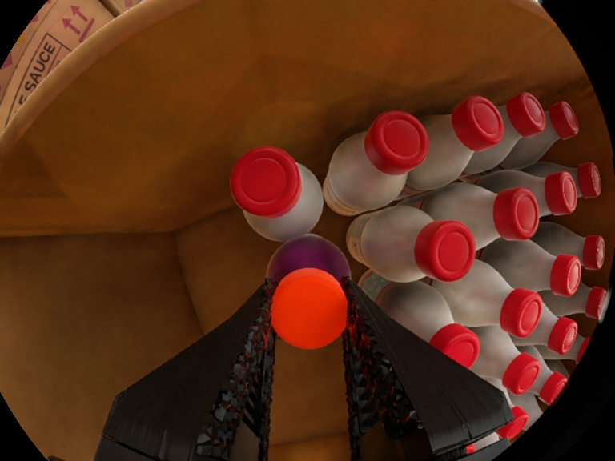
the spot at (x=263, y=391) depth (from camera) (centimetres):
6.8
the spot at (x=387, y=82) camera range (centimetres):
9.4
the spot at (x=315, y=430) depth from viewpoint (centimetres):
25.9
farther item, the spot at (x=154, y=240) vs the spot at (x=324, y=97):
spot at (x=154, y=240)
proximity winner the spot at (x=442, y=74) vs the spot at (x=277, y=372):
spot at (x=442, y=74)
